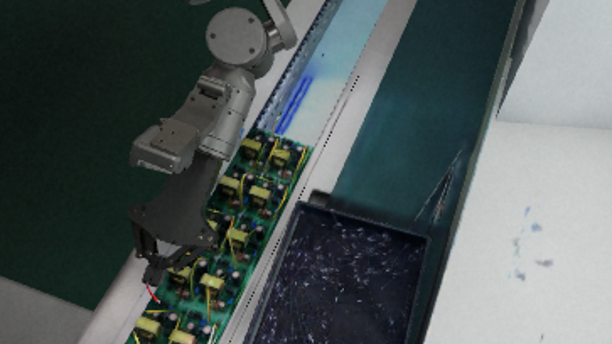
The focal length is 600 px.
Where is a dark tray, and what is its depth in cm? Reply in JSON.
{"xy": [354, 221], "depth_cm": 72.2}
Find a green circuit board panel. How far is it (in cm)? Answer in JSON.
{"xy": [186, 314], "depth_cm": 68.0}
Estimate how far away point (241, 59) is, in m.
0.578
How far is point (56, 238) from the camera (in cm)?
155.5
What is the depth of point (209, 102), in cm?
55.8
